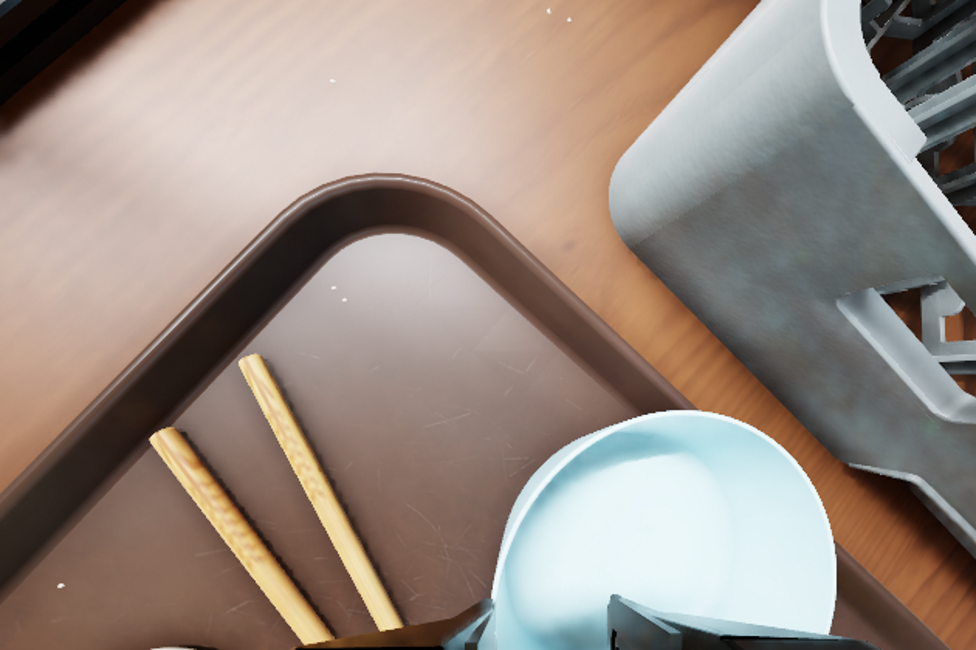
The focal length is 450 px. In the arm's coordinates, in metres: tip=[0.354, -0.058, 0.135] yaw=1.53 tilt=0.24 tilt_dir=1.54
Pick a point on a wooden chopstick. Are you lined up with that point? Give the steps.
Wooden chopstick: pixel (287, 438)
Going straight down, the gripper lands at: (513, 547)
Gap right in the picture ≈ -0.077 m
Gap up in the picture ≈ 0.045 m
Picture right, in the arm's axes = (cos(yaw), sin(yaw)) = (cos(1.53), sin(1.53)) = (0.041, 0.999)
Picture up, in the arm's axes = (-sin(yaw), cos(yaw)) = (-0.999, 0.041)
Move = gap right · picture right + gap up · picture up = -0.077 · (0.041, 0.999) + 0.045 · (-0.999, 0.041) = (-0.048, -0.075) m
Goal = tip + move = (0.354, -0.058) + (-0.048, -0.075) = (0.306, -0.133) m
Distance to move = √((-0.048)² + (-0.075)²) = 0.089 m
Lined up (within 0.02 m)? 0.089 ≥ 0.02, so no
